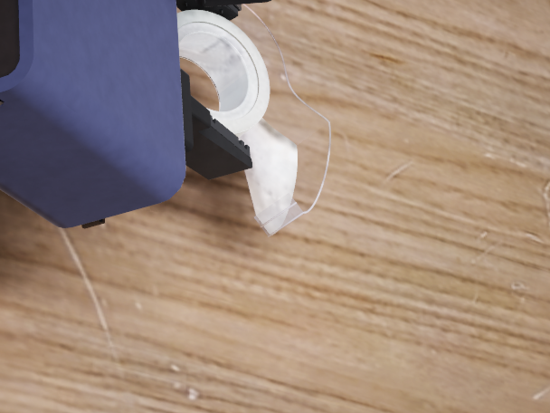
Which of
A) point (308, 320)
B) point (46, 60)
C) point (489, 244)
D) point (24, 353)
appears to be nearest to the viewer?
point (46, 60)

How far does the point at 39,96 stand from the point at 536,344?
318 mm

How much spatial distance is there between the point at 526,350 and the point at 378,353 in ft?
0.228

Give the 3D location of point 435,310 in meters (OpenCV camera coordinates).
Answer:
(0.058, 0.038, 0.827)

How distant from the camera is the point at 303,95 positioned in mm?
831

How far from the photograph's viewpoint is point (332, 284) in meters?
0.804

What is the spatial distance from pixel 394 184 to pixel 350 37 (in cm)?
6.0

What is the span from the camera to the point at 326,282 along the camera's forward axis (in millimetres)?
803

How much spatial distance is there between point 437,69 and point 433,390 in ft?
0.442

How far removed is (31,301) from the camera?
73.1cm

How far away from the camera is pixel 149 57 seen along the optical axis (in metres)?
0.641

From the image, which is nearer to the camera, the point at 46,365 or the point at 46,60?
the point at 46,60

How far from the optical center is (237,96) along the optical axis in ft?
2.445

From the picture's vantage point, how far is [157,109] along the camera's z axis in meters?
0.638

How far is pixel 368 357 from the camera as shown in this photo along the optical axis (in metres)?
0.800

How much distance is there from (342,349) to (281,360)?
2.7 centimetres

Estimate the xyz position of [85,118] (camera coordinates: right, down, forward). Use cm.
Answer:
(-5.0, -2.3, 60.1)

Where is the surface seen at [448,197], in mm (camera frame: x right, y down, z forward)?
(65, -3, 852)

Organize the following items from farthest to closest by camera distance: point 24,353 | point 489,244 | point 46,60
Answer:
1. point 489,244
2. point 24,353
3. point 46,60

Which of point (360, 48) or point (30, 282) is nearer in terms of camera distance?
point (30, 282)

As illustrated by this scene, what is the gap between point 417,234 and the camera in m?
0.836

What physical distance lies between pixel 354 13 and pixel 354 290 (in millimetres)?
116

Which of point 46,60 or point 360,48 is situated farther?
point 360,48
